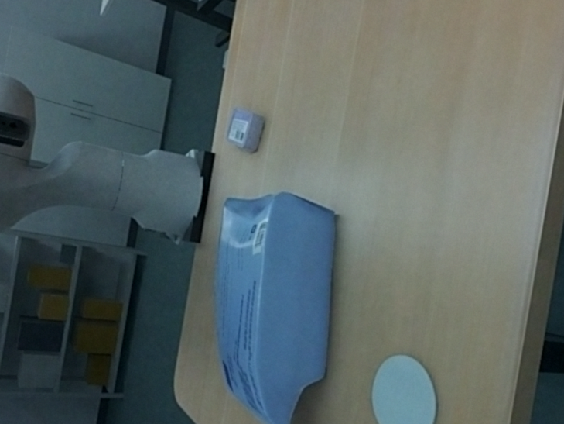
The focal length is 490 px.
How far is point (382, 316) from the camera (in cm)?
47.4
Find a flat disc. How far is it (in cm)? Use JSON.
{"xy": [405, 379], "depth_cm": 43.3}
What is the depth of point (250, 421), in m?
0.667
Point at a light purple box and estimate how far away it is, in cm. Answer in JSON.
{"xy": [245, 128], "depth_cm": 76.0}
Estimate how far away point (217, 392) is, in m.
0.767
